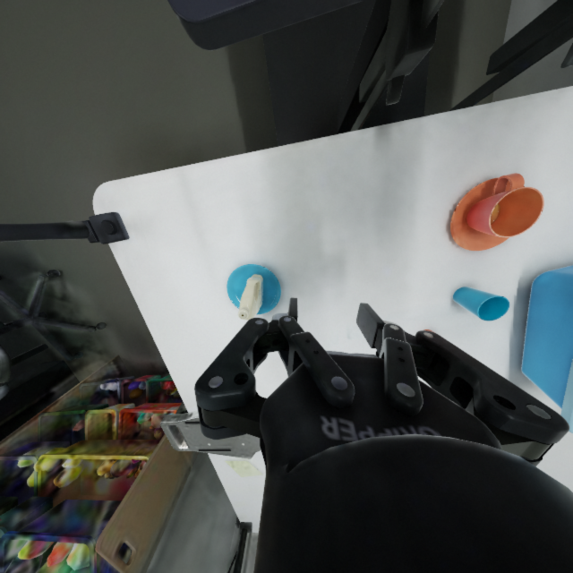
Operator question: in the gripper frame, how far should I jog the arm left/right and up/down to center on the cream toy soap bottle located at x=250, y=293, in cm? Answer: 10 cm to the left, 2 cm down.
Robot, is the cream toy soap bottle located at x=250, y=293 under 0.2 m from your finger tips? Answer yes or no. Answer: Yes.
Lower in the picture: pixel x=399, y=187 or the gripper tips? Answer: The gripper tips.
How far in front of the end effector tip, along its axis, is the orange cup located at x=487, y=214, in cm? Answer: Approx. 10 cm.
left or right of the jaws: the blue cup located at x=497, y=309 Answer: Right.
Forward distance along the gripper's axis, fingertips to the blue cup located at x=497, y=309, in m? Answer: Approx. 0.10 m.
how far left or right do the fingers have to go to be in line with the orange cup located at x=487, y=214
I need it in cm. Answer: 21 cm to the right.
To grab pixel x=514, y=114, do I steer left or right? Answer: Right.
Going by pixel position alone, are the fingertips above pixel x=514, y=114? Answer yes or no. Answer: No.
